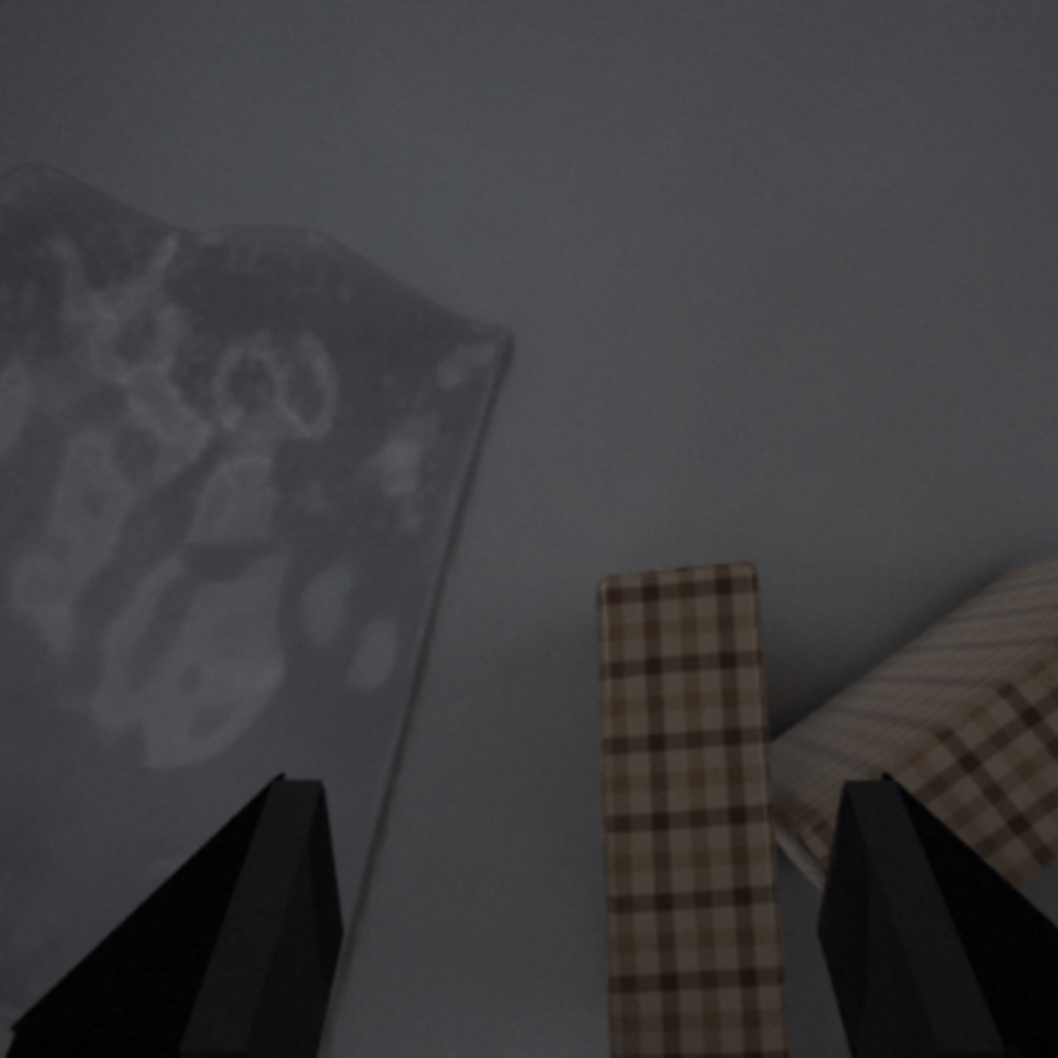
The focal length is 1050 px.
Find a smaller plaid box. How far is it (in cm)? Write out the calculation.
Position in the image: (695, 926)
Opposite edges: (602, 814), (773, 809)
Apparent size = √((773 − 602)² + (814 − 809)²) = 171 px
Actual size ≈ 3.0 cm
Distance = focal length × actual size / apparent size = 1050 × 3.0 / 171 = 18.4 cm
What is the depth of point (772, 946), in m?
0.18
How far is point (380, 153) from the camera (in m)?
0.32
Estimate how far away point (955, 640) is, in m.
0.25
